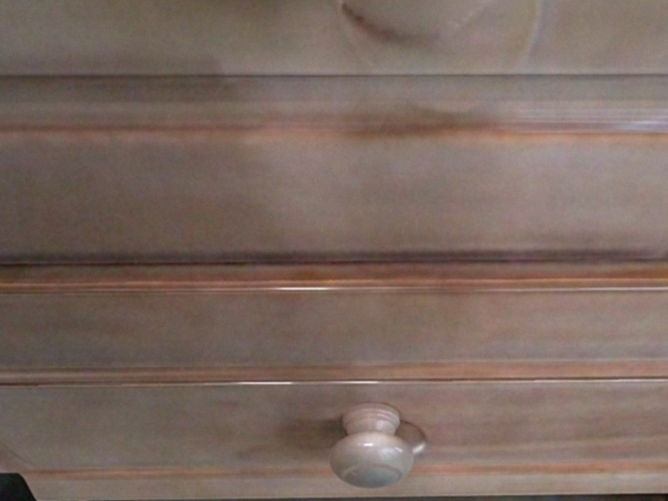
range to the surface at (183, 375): 6.0in
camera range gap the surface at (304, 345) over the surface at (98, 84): 1.9in
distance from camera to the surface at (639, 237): 4.0in
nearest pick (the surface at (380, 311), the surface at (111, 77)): The surface at (111, 77)
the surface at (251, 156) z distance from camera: 3.6in
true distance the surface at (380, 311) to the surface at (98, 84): 3.2in
